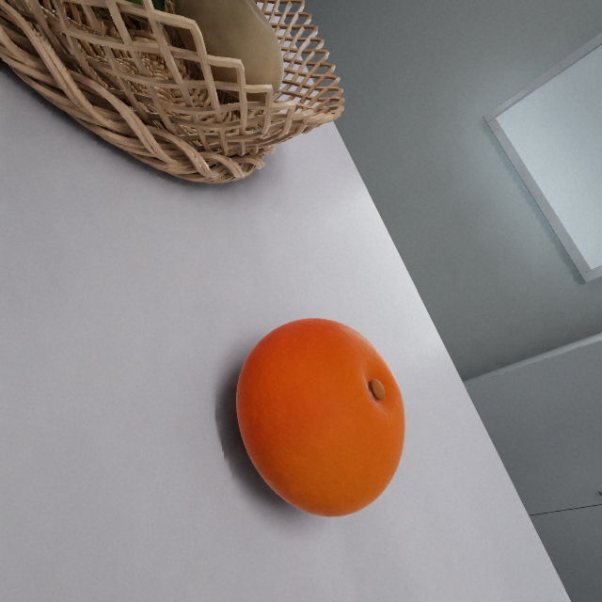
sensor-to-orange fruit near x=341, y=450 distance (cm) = 12.2
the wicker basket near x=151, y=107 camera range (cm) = 17.6
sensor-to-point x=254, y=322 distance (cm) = 19.0
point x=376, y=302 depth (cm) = 31.8
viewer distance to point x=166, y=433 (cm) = 13.0
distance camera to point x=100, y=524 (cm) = 10.4
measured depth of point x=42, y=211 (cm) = 13.2
